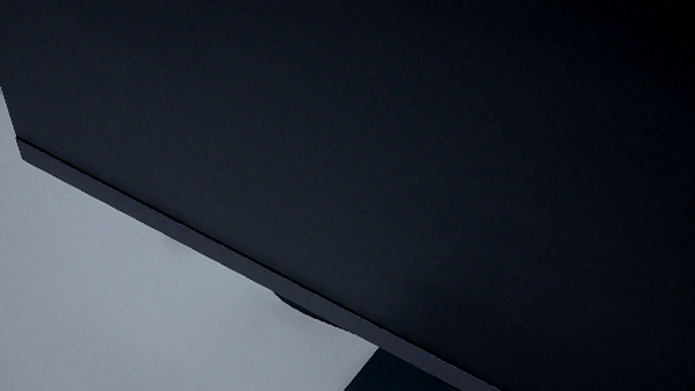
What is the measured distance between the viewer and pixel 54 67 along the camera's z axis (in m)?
1.03

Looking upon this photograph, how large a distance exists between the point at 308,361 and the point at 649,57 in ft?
1.44

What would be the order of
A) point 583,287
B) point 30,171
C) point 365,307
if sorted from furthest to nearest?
point 30,171
point 365,307
point 583,287

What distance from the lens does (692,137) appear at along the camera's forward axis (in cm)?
77.8

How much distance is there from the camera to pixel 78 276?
1209mm

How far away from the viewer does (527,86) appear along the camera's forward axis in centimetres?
81.5

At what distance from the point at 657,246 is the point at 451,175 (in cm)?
9.4

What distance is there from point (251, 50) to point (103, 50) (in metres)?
0.10

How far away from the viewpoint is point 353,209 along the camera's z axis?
3.132ft

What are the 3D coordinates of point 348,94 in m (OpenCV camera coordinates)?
(0.000, -0.040, 0.892)

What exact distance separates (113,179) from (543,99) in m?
0.32

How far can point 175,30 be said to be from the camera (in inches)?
36.92

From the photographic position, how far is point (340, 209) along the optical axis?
0.96 metres

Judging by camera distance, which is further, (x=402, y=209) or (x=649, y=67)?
(x=402, y=209)

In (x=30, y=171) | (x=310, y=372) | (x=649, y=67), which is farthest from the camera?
(x=30, y=171)

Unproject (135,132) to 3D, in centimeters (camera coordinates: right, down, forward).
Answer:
(-9.6, -2.9, 102.5)

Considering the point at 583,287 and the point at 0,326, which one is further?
the point at 0,326

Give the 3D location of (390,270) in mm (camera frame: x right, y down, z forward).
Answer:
(18, 32, 973)

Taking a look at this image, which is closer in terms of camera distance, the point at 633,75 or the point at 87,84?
the point at 633,75

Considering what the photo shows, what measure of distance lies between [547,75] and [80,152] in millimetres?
335

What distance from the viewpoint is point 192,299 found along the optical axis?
1193mm

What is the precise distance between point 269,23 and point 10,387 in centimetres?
35.3

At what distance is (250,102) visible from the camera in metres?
0.94
